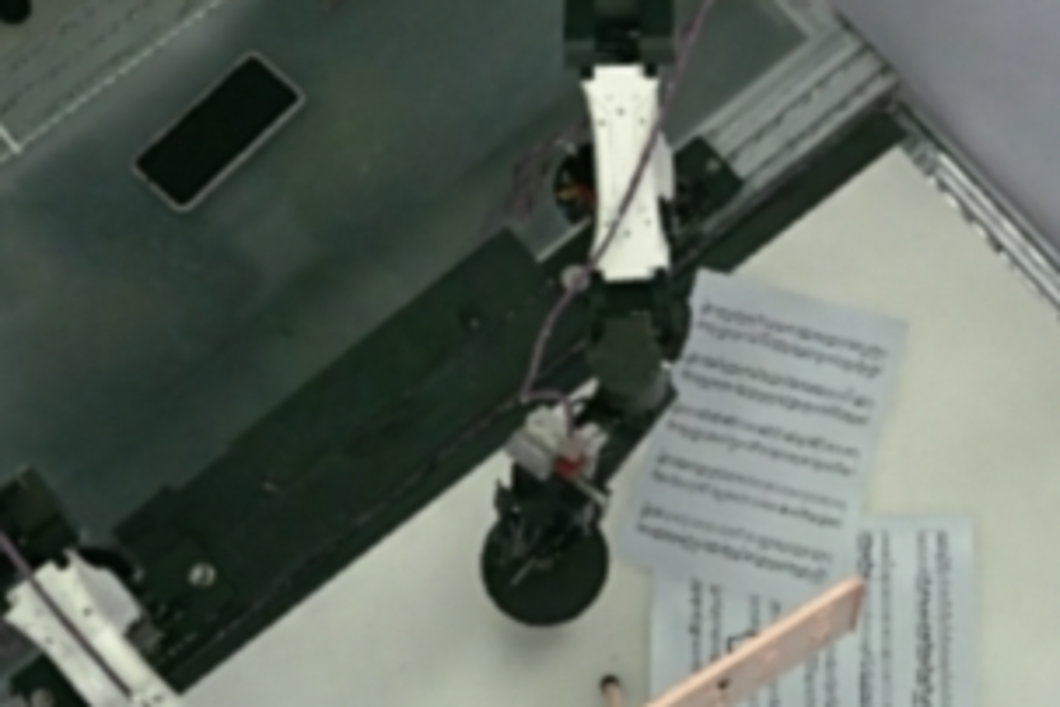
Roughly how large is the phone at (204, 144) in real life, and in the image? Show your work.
True size: about 16.7 cm
Opposite edges: (154, 191), (280, 73)
Size in the image = sqrt((280 - 154)^2 + (191 - 73)^2) = 173 px
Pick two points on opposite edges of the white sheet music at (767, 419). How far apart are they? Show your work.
True size: about 29.5 cm
Opposite edges: (723, 587), (801, 294)
Size in the image = sqrt((801 - 723)^2 + (587 - 294)^2) = 303 px
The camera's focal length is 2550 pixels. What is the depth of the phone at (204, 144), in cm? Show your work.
Depth = focal length * true size / size in the image = 2550 * 16.7 / 173 = 246.2 cm
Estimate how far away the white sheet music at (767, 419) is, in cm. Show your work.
Depth = focal length * true size / size in the image = 2550 * 29.5 / 303 = 248.3 cm
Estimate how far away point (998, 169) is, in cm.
249.0
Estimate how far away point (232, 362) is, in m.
2.408
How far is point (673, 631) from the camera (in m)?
2.337
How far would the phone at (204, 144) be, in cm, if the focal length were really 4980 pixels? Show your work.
Depth = focal length * true size / size in the image = 4980 * 16.7 / 173 = 480.7 cm
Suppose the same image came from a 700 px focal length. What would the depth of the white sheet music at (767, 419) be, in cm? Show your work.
Depth = focal length * true size / size in the image = 700 * 29.5 / 303 = 68.2 cm
